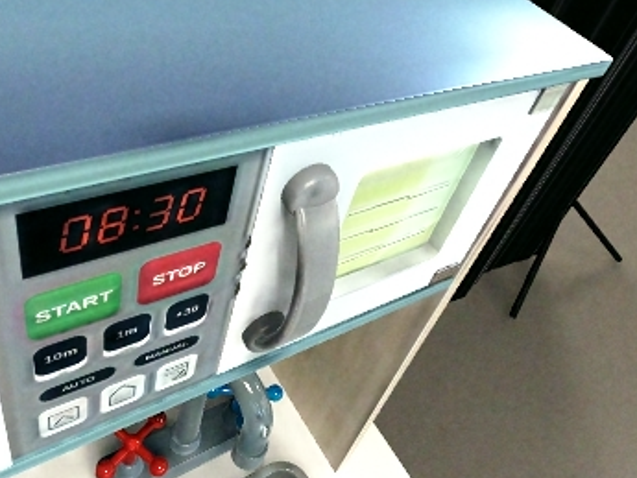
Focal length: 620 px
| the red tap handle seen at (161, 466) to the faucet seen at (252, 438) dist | 0.087 meters |
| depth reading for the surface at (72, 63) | 0.158 meters |
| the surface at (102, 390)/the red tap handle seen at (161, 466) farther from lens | the red tap handle seen at (161, 466) |
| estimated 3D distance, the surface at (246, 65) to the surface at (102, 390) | 0.125 meters |
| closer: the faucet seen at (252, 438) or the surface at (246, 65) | the surface at (246, 65) |
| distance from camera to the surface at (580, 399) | 1.668 meters |
